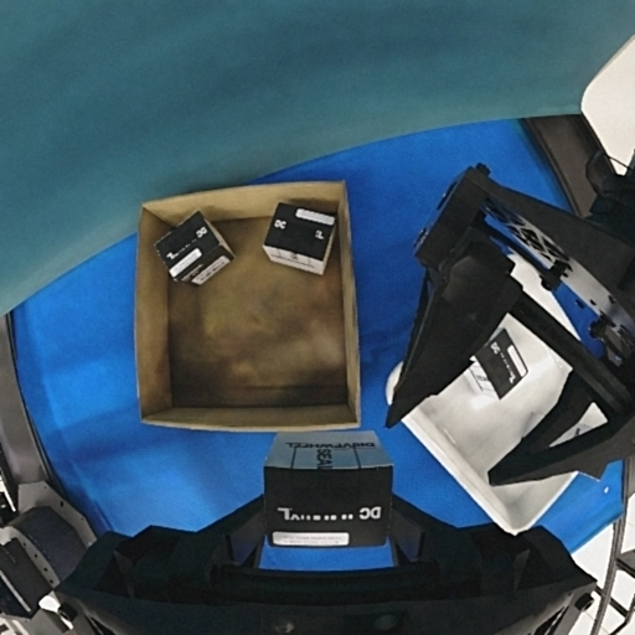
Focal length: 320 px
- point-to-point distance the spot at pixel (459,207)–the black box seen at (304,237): 8.0 inches
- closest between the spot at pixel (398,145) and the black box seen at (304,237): the black box seen at (304,237)
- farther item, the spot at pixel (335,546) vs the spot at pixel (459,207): the spot at pixel (335,546)
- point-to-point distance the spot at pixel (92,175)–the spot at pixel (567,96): 26.8 inches
